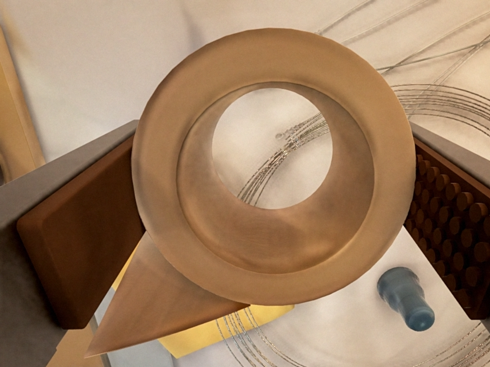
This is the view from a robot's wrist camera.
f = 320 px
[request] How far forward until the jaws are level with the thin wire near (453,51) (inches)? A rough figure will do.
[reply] 3 in
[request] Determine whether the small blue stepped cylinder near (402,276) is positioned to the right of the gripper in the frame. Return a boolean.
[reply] true
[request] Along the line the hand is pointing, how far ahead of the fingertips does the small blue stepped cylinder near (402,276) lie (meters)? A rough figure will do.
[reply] 0.05 m
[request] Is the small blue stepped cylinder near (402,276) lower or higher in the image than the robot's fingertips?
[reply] lower
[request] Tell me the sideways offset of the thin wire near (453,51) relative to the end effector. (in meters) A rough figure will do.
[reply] right by 0.09 m
